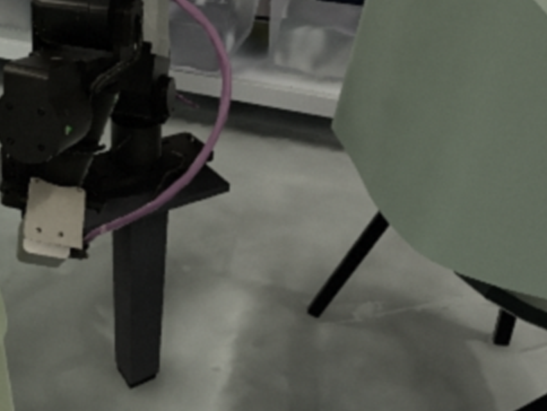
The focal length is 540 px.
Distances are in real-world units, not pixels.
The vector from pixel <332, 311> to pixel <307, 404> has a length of 23.8 centimeters.
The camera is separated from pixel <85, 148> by 45.0 centimeters.
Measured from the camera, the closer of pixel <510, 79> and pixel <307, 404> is pixel <510, 79>.
